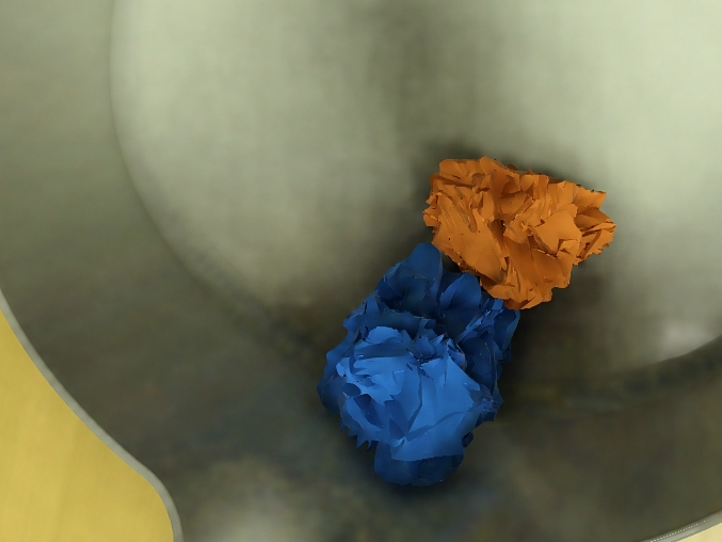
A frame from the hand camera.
The blue crumpled paper @ <429, 363> is how far from the camera in mm? Just the number.
153
Looking at this photo, is the surface at <517, 221> or the surface at <470, 48> farther from where the picture was taken?
surface at <470, 48>
What is the distance between the orange crumpled paper @ <506, 220> and the surface at <252, 212>, measured point to point in mm? Just the number.
74
the surface at <94, 0> vs the orange crumpled paper @ <506, 220>, which is further away
surface at <94, 0>
Estimate the true distance between the blue crumpled paper @ <429, 363> and the surface at <481, 13>. In mm, please. Just the number.
90
Please tell me the depth of the surface at <272, 403> as seen from the camera. In mm, please. Just the number.
183
